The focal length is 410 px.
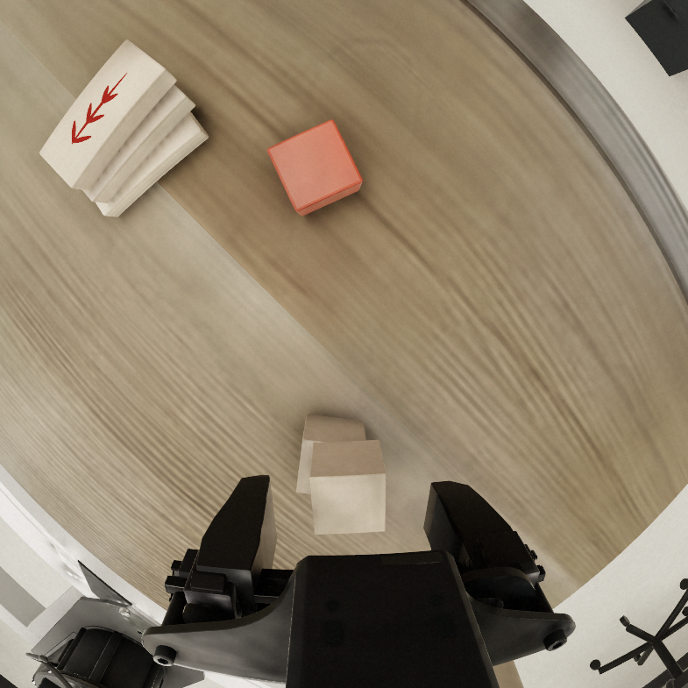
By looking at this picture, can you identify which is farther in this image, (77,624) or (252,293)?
(77,624)

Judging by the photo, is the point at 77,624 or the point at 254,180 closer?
the point at 254,180

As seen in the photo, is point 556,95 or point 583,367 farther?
point 583,367

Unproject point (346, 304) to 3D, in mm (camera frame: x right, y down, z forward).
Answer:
(1, -18, 189)

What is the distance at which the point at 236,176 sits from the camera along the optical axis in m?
0.173

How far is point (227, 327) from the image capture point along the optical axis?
7.50 inches

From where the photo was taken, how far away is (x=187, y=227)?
0.585 feet

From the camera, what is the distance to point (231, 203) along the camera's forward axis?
0.176 m

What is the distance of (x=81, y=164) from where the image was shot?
0.424 ft

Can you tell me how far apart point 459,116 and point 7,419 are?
1.045 ft

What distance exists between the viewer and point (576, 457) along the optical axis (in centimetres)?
21.4

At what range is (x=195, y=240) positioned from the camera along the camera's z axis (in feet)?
0.590

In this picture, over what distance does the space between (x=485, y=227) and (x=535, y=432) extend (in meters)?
0.115

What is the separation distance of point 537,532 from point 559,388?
0.330 feet

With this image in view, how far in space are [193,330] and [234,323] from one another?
0.85 inches

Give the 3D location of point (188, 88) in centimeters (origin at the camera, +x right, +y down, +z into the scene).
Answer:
(-7.4, -12.3, 16.1)

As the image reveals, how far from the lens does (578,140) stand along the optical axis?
17.1 cm
